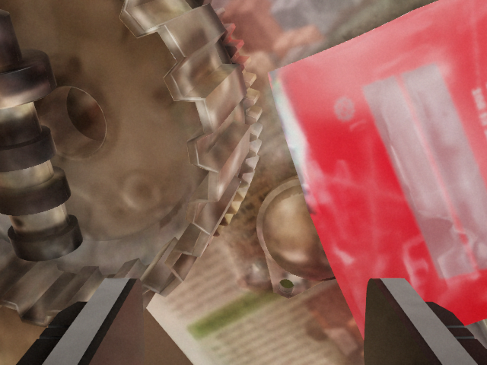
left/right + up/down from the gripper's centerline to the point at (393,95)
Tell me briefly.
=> Slide 0.042 m right and 0.046 m up.
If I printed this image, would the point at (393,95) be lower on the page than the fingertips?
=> No.
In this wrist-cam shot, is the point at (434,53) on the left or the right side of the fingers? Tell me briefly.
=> Pretty sure it's right.
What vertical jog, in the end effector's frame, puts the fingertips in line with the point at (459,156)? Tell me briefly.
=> 0.029 m up in the wrist view.
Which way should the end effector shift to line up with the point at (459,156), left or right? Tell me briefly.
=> I'm going with right.
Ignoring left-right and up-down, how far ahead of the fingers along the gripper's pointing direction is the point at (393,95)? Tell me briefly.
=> 0.056 m or so.
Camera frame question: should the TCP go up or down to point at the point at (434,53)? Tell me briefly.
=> The answer is up.
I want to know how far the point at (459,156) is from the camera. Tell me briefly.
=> Around 0.153 m.
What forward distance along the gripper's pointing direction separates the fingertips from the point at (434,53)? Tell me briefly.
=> Around 0.054 m forward.
